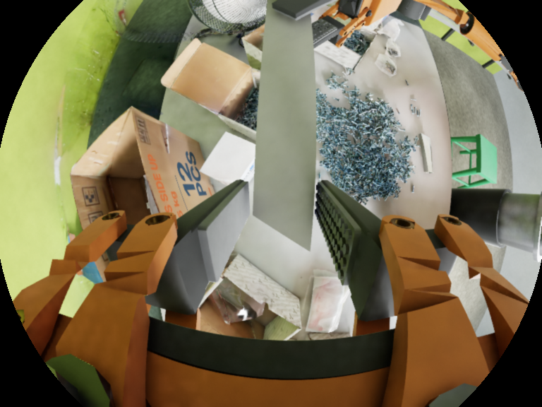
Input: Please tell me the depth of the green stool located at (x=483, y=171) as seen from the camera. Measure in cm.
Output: The green stool located at (x=483, y=171) sits about 65.7 cm away.
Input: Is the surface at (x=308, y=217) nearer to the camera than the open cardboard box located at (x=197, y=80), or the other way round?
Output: The surface at (x=308, y=217) is the nearer one.
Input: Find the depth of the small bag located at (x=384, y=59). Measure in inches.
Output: About 14.4 in.
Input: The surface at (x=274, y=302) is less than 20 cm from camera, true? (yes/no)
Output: No.
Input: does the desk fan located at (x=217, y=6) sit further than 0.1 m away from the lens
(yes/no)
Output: Yes.
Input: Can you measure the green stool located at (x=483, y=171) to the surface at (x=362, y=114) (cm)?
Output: It's about 118.4 cm.
